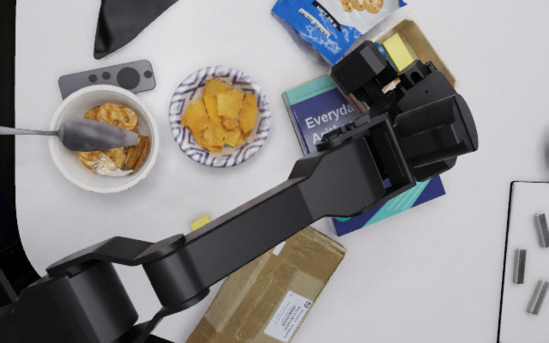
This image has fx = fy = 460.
How far is pixel (77, 64) from me, looking through this camera (centimeters)?
Answer:
69
Say how far pixel (77, 64) is from the metal bar at (519, 268). Report lengths in centimeters.
Answer:
79
Camera distance of the metal bar at (519, 268) (centimeters)?
Answer:
77
What depth would a depth sensor at the camera report for pixel (493, 158) (centimeters)?
Answer:
77
Between pixel (54, 289) and pixel (328, 241), what's closest to the camera?
Answer:
pixel (54, 289)
